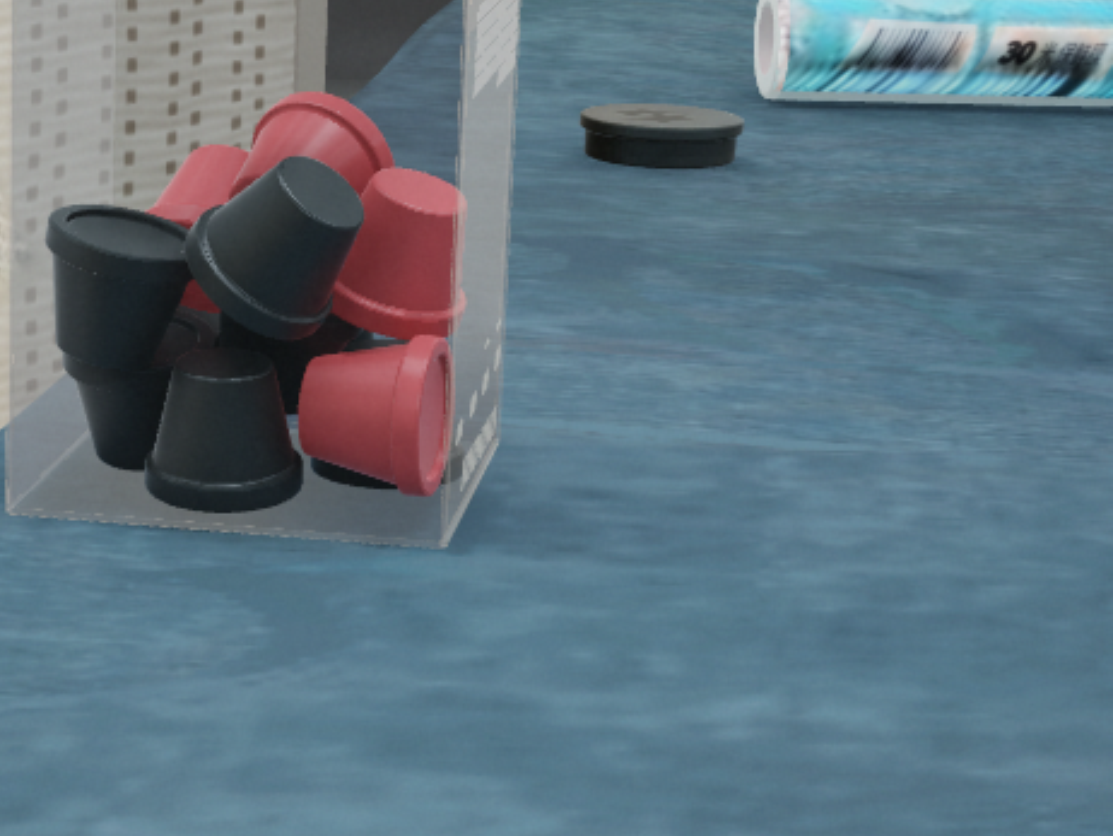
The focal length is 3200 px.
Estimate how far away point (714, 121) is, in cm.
102.9
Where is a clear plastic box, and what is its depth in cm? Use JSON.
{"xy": [350, 128], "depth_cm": 57.8}
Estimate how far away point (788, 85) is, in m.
1.162
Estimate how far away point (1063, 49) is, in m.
1.160
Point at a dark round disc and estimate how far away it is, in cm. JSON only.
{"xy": [692, 128], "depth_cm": 101.4}
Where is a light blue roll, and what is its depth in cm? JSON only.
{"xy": [993, 34], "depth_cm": 115.8}
